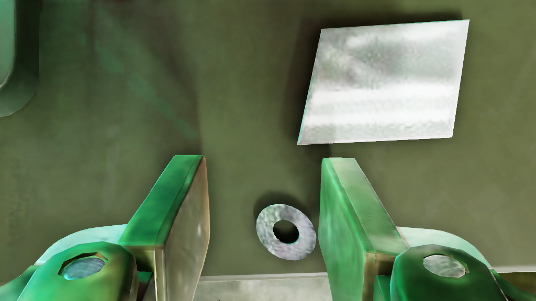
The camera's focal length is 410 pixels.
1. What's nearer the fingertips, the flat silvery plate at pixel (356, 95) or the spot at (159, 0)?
The flat silvery plate at pixel (356, 95)
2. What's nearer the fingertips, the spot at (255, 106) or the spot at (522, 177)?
The spot at (255, 106)
